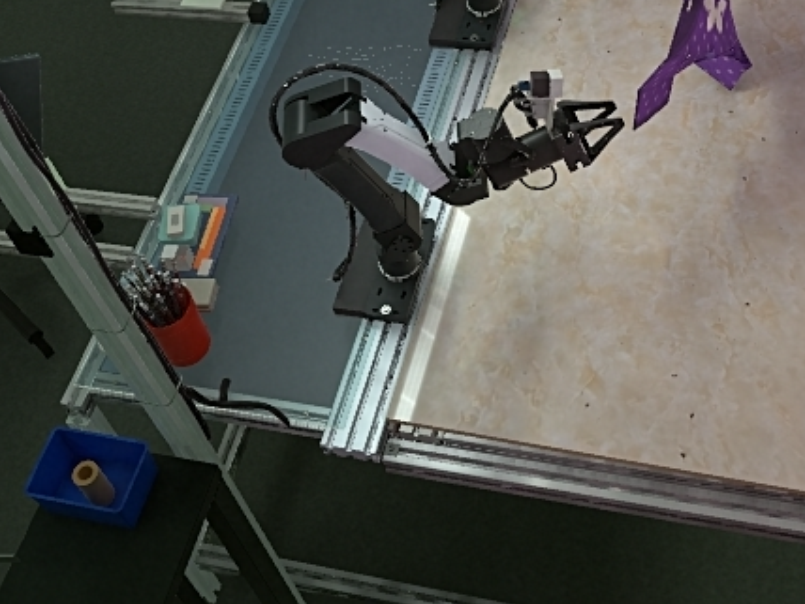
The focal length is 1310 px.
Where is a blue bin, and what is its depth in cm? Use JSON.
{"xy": [117, 456], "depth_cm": 201.9}
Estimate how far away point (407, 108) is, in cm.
188.9
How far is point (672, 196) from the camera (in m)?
2.16
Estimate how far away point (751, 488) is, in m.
1.82
